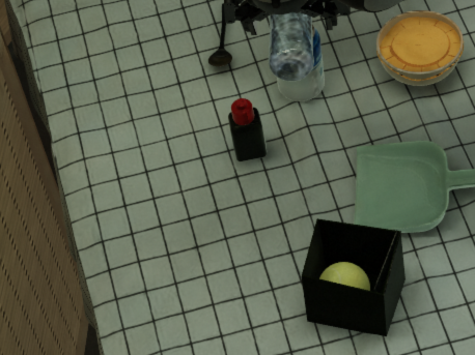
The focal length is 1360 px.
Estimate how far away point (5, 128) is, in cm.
205.9
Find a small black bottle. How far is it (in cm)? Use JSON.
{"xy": [244, 139], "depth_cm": 176.7}
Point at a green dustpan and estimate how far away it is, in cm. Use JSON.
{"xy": [411, 189], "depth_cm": 175.5}
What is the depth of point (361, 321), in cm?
161.8
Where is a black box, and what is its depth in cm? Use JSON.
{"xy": [327, 236], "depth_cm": 164.1}
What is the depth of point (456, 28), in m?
1.844
